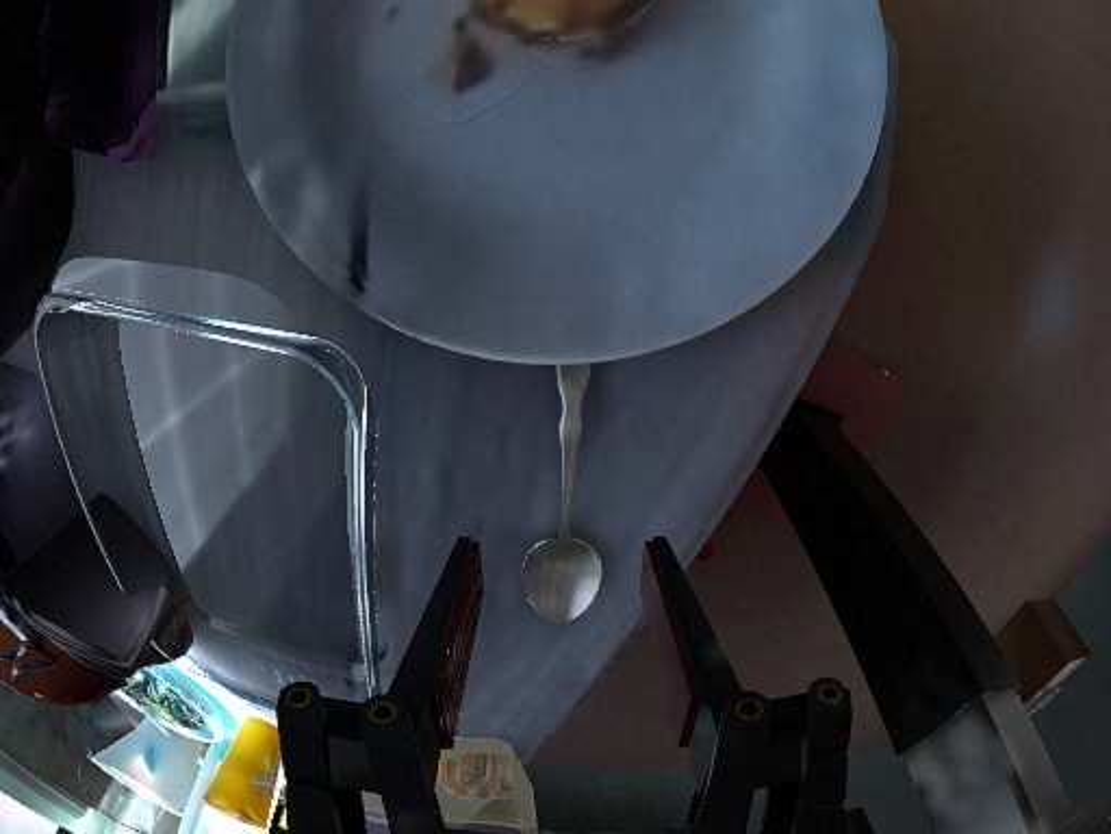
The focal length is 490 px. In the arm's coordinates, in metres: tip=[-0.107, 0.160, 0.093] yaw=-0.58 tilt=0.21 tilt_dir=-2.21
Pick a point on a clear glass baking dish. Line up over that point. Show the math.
Clear glass baking dish: at (172, 461)
Going straight down, the gripper lands at: (562, 481)
Error right in the picture: about -0.217 m
Error up in the picture: about -0.001 m
Picture right, in the arm's axes = (cos(yaw), sin(yaw)) = (cos(-0.58), sin(-0.58)) = (0.836, -0.548)
Picture up, in the arm's axes = (-sin(yaw), cos(yaw)) = (0.548, 0.836)
Move = error right * picture right + error up * picture up = -0.217 * (0.836, -0.548) + (-0.001) * (0.548, 0.836) = (-0.182, 0.118) m
Target = tip + move = (-0.107, 0.160) + (-0.182, 0.118) = (-0.289, 0.278) m
Distance to move = sqrt((-0.182)^2 + 0.118^2) = 0.217 m
Lined up before moving (within 0.02 m)? 0.217 >= 0.02, so no
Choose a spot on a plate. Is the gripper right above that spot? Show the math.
Plate: at (417, 205)
Going straight down, the gripper lands at: (562, 481)
Error right in the picture: about -0.049 m
Error up in the picture: about 0.114 m
Picture right, in the arm's axes = (cos(yaw), sin(yaw)) = (cos(-0.58), sin(-0.58)) = (0.836, -0.548)
Picture up, in the arm's axes = (-sin(yaw), cos(yaw)) = (0.548, 0.836)
Move = error right * picture right + error up * picture up = -0.049 * (0.836, -0.548) + 0.114 * (0.548, 0.836) = (0.022, 0.122) m
Target = tip + move = (-0.107, 0.160) + (0.022, 0.122) = (-0.085, 0.282) m
Distance to move = sqrt(0.022^2 + 0.122^2) = 0.124 m
Lined up (within 0.02 m)? 0.124 >= 0.02, so no
